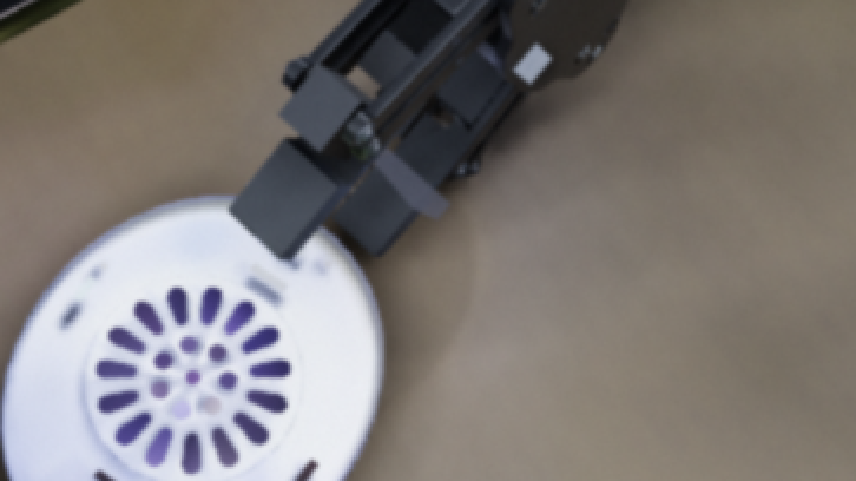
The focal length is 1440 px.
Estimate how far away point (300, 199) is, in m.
0.279
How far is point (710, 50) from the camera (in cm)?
38.0
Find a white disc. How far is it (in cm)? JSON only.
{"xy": [182, 317], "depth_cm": 34.4}
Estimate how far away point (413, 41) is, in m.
0.277
